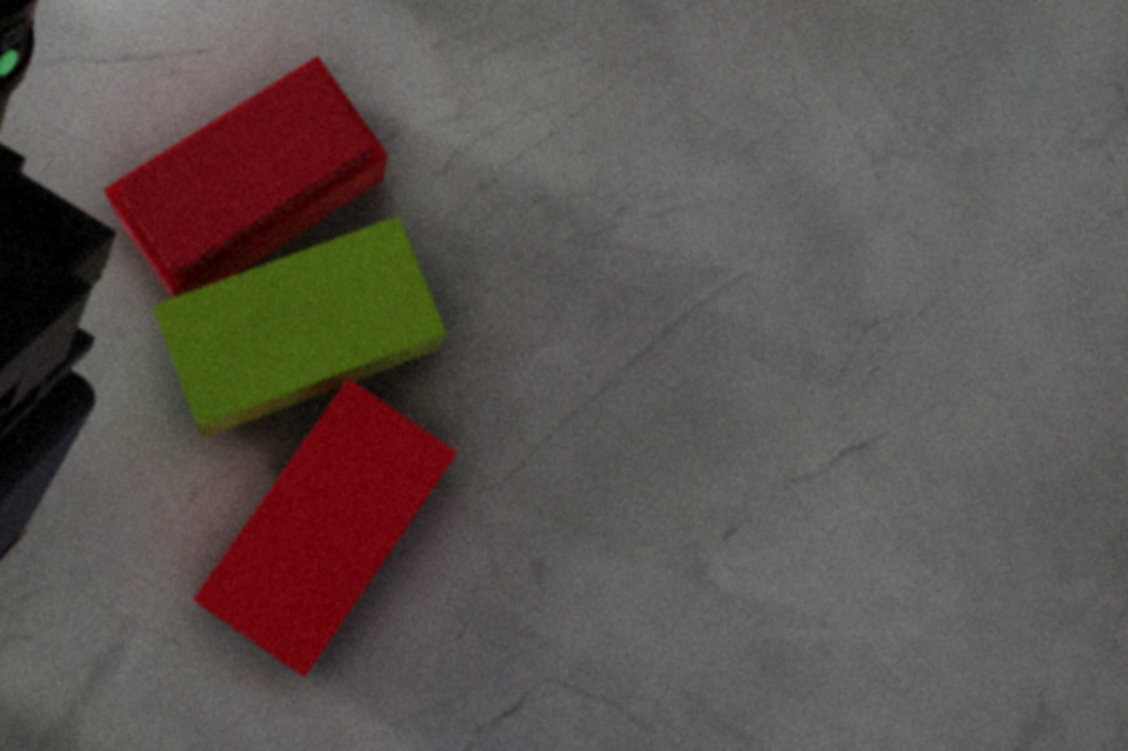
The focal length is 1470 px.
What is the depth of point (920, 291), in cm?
38.9
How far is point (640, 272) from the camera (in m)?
0.386
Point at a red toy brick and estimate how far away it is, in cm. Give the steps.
Position in the image: (314, 499)
Opposite edges: (248, 639), (402, 414)
Apparent size = √((402 − 248)² + (639 − 414)²) = 273 px
Actual size ≈ 6.4 cm
Distance from the camera = focal length × actual size ÷ apparent size = 1470 × 6.4 ÷ 273 = 34.5 cm
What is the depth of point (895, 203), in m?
0.393
